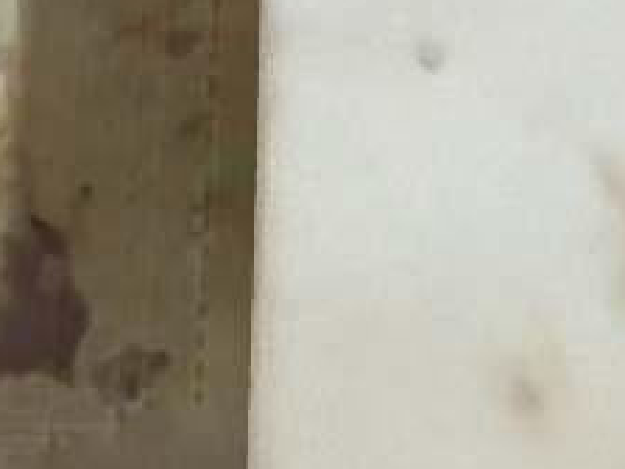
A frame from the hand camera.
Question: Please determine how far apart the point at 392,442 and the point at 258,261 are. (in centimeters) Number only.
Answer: 3.5

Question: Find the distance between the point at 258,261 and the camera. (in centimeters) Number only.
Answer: 21.2

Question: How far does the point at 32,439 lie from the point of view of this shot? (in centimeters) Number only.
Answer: 50.3

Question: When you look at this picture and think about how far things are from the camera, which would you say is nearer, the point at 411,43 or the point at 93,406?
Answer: point at 411,43

